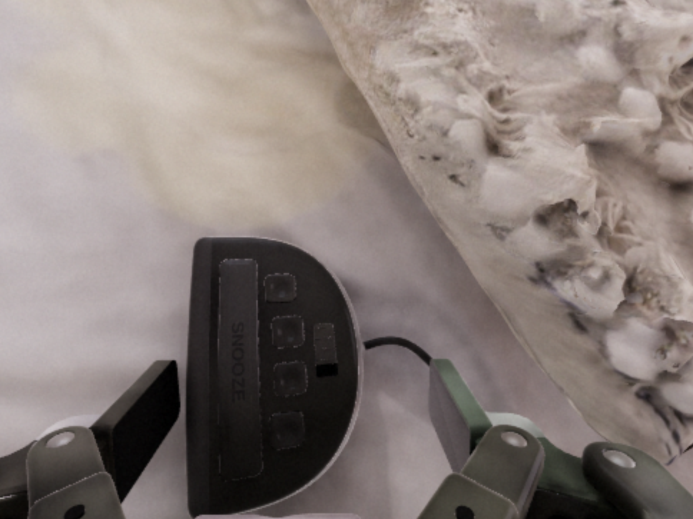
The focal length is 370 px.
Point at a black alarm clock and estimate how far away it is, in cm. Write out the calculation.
Location: (272, 335)
Edge pixels: (274, 239), (274, 503)
Apparent size = 503 - 239 = 264 px
True size ≈ 8.6 cm
Distance from the camera = focal length * true size / apparent size = 370 * 8.6 / 264 = 12.1 cm
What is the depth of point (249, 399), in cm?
11.7
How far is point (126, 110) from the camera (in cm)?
20.4
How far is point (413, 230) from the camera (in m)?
0.19
